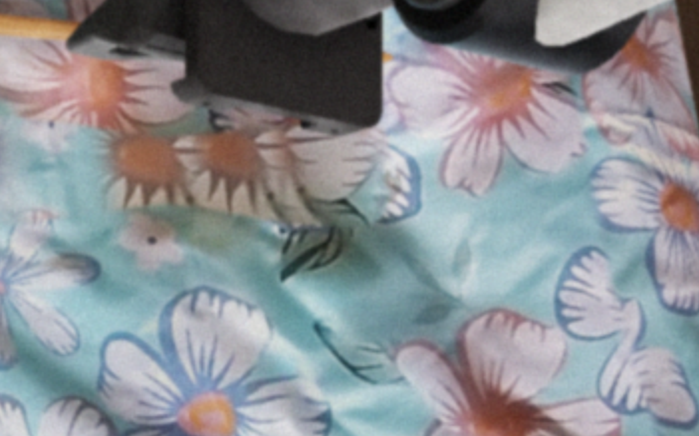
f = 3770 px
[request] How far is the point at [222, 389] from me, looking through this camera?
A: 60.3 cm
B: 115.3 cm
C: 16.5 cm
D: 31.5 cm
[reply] B: 115.3 cm
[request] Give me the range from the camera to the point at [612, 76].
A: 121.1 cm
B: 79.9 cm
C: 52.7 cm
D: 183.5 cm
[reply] A: 121.1 cm
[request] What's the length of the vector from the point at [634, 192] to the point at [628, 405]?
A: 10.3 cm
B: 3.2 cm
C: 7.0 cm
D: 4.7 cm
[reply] C: 7.0 cm
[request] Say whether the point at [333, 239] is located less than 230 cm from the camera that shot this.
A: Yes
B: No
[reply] A: Yes
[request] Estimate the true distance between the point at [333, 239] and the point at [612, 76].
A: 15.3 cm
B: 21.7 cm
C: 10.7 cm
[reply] C: 10.7 cm
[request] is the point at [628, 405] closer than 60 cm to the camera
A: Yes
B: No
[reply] B: No
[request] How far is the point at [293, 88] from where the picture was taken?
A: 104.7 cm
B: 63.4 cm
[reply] A: 104.7 cm
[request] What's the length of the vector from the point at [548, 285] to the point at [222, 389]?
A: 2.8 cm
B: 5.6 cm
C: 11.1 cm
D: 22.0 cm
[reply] C: 11.1 cm
